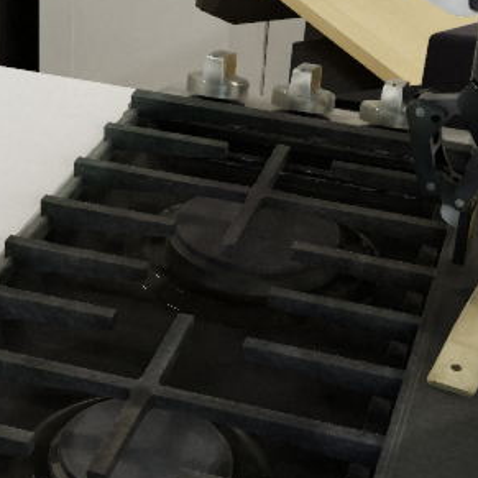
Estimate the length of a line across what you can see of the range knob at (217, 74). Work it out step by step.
True span ≈ 3.9 cm
Opposite edges: (217, 50), (217, 98)
Span in pixels = 98 - 50 = 48 px
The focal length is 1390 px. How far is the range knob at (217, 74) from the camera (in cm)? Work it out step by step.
Depth = focal length * true span / span in pixels = 1390 * 3.9 / 48 = 112.9 cm
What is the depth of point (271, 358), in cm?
76.0
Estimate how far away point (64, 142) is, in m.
1.04
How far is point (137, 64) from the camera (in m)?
2.69
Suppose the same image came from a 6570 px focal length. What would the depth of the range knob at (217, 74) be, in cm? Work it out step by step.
Depth = focal length * true span / span in pixels = 6570 * 3.9 / 48 = 533.8 cm
